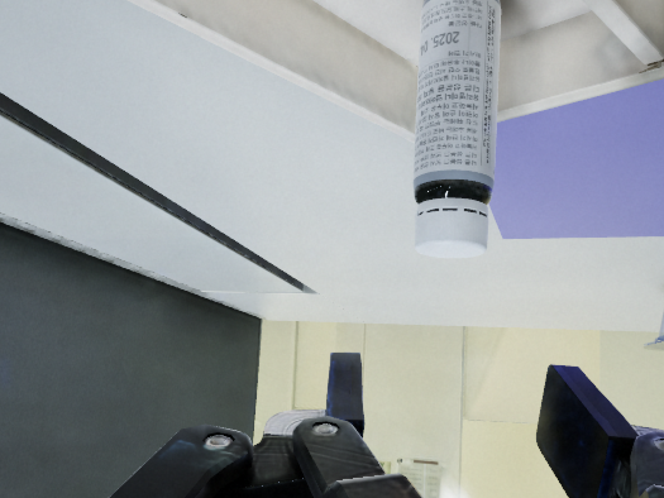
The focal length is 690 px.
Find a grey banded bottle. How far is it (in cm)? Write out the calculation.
Location: (463, 63)
Edges: (417, 89), (498, 92)
Apparent size = sqrt((498 - 417)^2 + (92 - 89)^2) = 81 px
True size: about 2.3 cm
Distance from the camera = focal length * true size / apparent size = 690 * 2.3 / 81 = 19.6 cm
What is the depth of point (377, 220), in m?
0.48
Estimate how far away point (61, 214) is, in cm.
52.0
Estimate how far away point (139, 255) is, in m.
0.67
